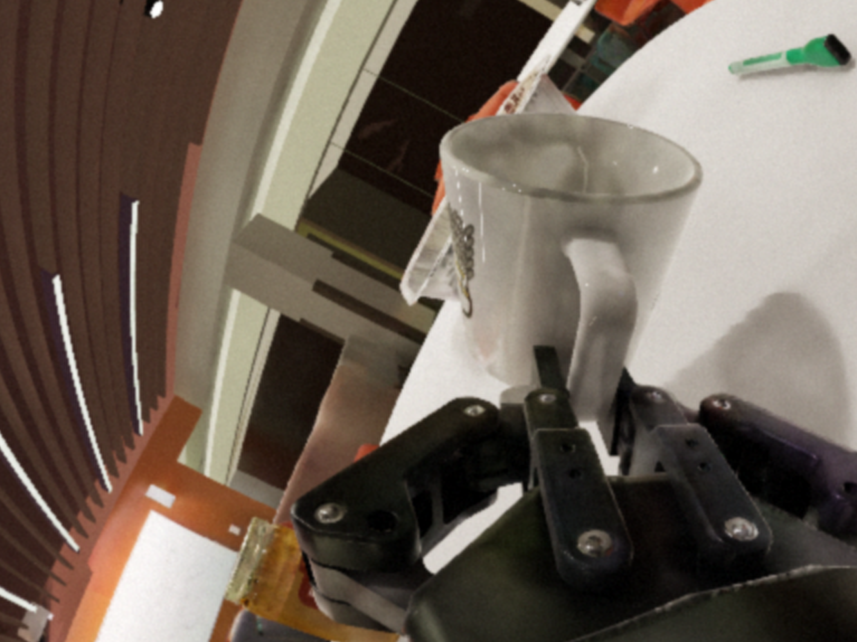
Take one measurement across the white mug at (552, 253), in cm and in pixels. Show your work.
True size ≈ 7.9 cm
Edges: (448, 214), (661, 294)
Apparent size = sqrt((661 - 448)^2 + (294 - 214)^2) = 228 px
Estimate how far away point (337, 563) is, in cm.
7.9
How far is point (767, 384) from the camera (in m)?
0.19
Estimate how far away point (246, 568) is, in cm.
34.1
